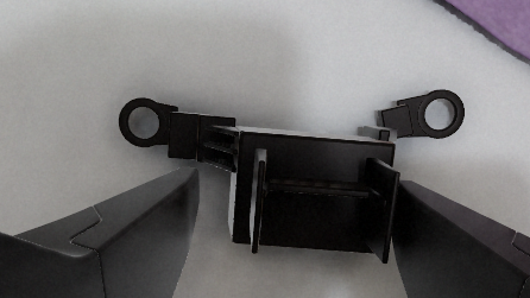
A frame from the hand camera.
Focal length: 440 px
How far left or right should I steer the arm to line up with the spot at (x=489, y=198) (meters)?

0.065 m right

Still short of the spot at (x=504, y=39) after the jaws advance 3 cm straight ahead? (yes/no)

yes

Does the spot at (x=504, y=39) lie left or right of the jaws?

right

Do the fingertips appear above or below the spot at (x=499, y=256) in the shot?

above

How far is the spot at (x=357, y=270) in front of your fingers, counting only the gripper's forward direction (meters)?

about 0.016 m

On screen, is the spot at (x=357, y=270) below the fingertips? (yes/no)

yes

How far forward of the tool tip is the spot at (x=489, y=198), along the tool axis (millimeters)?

about 30 mm

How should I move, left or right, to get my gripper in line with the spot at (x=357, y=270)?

right

